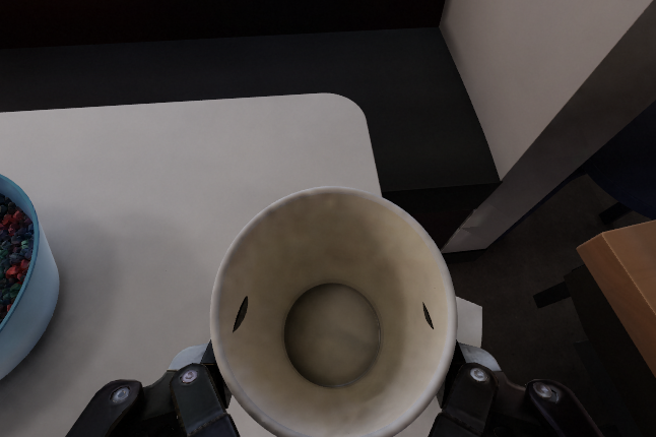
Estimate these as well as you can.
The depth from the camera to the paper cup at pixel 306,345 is 21 cm.
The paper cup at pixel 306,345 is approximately 9 cm in width.
